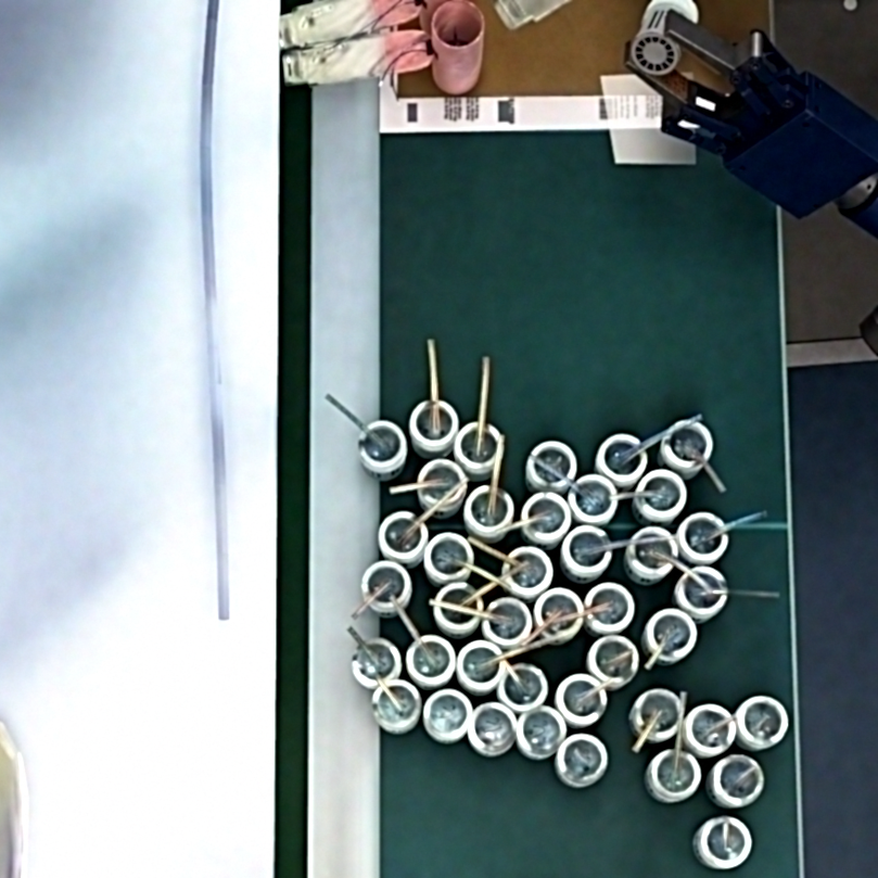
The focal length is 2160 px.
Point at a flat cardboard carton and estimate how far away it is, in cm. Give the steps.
Position in the image: (428, 116)
Edge pixels: (380, 103), (605, 103)
Span in the image = 605 − 380 = 225 px
True span ≈ 17.6 cm
Depth = focal length × true span ÷ span in the image = 2160 × 17.6 ÷ 225 = 169.0 cm
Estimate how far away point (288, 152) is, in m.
1.698
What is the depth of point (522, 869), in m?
1.586
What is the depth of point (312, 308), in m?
1.668
